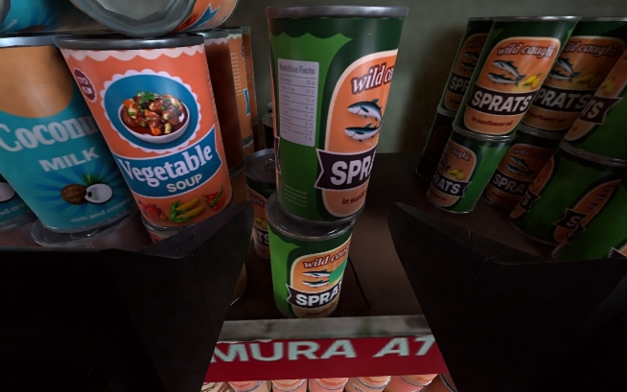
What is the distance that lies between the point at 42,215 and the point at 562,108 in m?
0.39

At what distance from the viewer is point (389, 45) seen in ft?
0.29

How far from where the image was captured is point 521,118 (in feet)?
0.76

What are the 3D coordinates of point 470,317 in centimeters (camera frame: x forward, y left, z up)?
(6.5, -4.0, -3.2)

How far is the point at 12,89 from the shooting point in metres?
0.08

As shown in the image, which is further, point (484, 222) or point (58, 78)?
point (484, 222)

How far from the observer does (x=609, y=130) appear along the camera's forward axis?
0.662 feet

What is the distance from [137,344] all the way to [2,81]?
0.11m

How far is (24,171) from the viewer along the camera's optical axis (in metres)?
0.10

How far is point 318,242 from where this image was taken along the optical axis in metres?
0.12

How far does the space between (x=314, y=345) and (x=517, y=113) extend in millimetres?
251

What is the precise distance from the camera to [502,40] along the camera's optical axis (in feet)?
0.68

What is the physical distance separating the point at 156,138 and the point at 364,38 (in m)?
0.09

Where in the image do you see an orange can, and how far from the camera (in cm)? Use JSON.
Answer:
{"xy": [145, 80], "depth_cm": 8.5}

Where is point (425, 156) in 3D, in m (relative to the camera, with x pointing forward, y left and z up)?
(0.343, -0.148, 0.052)

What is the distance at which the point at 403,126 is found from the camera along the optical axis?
0.40 meters

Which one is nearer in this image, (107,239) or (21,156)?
(21,156)

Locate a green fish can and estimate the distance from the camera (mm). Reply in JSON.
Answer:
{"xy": [321, 185], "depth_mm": 112}

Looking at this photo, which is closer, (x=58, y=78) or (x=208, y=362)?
(x=208, y=362)
